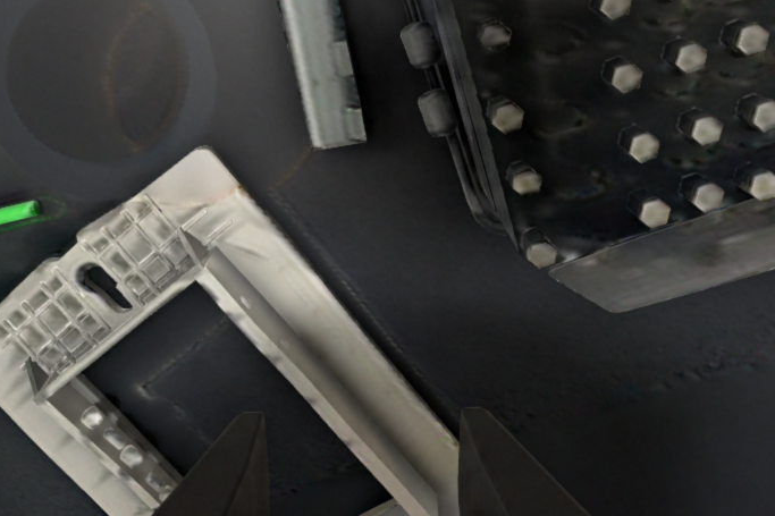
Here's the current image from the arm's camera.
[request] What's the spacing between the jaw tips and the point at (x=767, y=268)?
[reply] Approximately 7.0 centimeters
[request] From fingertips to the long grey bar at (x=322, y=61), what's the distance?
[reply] Approximately 7.3 centimeters
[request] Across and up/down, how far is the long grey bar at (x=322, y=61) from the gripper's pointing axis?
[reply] Left by 0.6 centimeters; up by 2.9 centimeters
